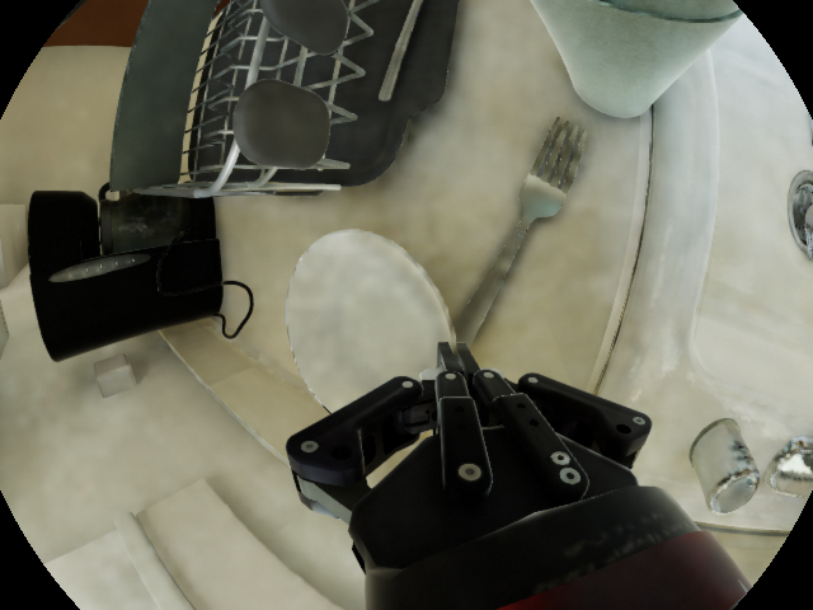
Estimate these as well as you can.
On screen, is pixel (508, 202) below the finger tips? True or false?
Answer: False
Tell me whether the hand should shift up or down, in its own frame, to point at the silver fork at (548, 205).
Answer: Up
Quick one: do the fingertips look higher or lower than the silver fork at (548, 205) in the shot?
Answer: Lower
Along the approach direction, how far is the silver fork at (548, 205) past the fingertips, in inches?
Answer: 1.0 inches
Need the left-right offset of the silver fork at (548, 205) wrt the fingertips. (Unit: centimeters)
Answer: Right 6.5 centimeters
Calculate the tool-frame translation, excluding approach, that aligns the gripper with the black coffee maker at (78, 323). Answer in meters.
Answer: Left 0.438 meters, down 0.011 meters
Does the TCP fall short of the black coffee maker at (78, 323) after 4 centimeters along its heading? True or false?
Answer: True
